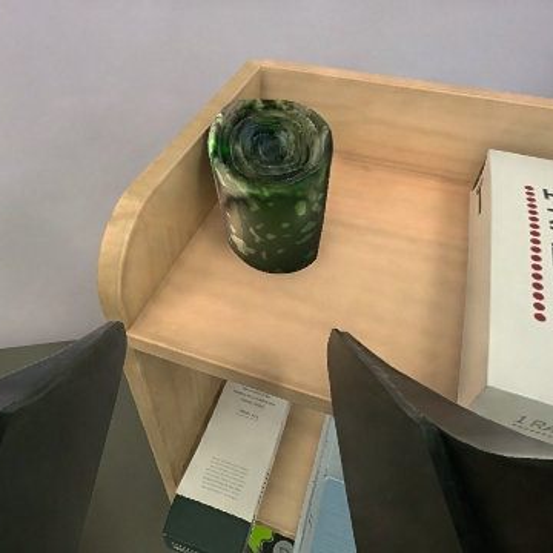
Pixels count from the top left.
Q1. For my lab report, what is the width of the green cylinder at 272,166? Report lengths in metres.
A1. Probably around 0.055m.

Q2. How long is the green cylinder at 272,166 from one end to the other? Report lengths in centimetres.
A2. I'd put the green cylinder at 272,166 at 9.9cm.

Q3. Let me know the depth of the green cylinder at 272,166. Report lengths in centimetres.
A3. I'd say 22.2cm.

